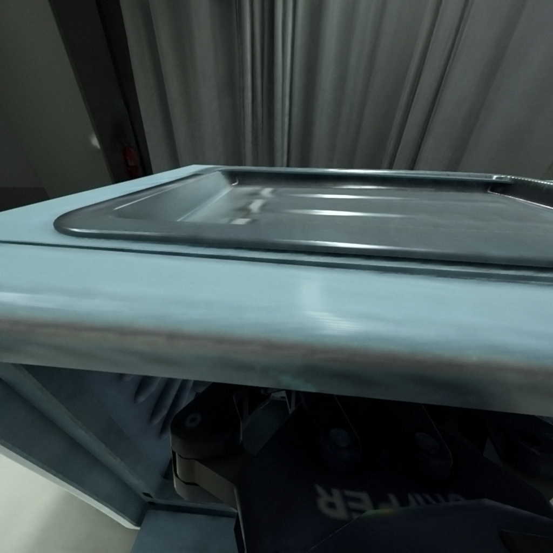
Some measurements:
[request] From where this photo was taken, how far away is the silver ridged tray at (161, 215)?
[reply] around 3.2 inches
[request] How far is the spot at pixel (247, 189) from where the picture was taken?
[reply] around 6.1 inches
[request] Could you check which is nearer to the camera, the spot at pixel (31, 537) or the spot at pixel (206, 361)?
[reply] the spot at pixel (206, 361)
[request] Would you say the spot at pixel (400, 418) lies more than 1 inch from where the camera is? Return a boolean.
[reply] true
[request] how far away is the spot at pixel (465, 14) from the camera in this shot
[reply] around 33.8 inches
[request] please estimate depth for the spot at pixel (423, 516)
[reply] around 1.2 inches
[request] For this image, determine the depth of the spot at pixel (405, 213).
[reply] around 4.2 inches
